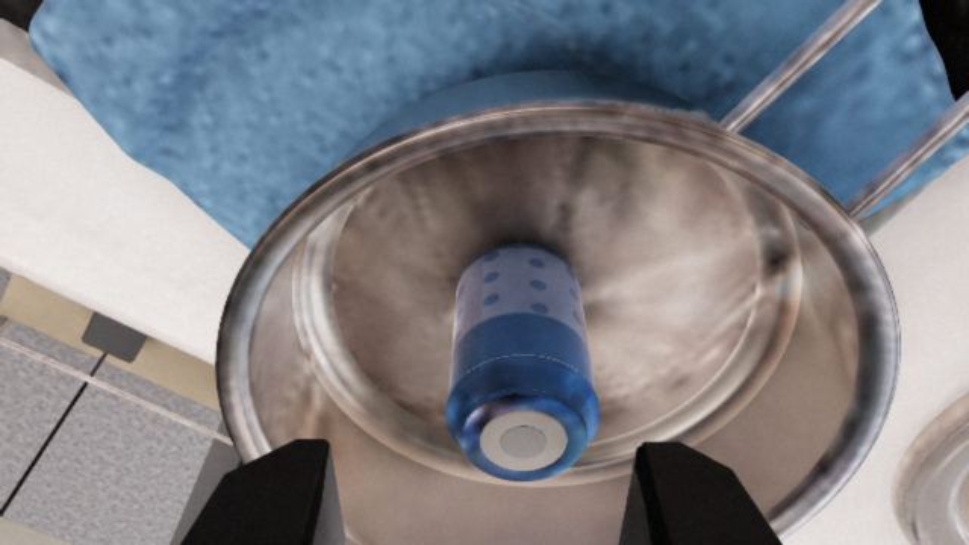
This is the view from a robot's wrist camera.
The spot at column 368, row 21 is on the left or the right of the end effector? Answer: Left.
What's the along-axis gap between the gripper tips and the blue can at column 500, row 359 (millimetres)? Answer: Roughly 11mm.
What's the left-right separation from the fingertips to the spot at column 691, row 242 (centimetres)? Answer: 3.5cm right or so.
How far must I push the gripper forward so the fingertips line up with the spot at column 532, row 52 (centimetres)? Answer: Still 4.7cm.
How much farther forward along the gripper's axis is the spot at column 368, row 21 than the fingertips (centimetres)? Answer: About 4.7cm.
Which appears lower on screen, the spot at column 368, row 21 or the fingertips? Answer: In the image, the fingertips appear lower than the spot at column 368, row 21.
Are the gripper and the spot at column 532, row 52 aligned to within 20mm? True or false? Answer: False.
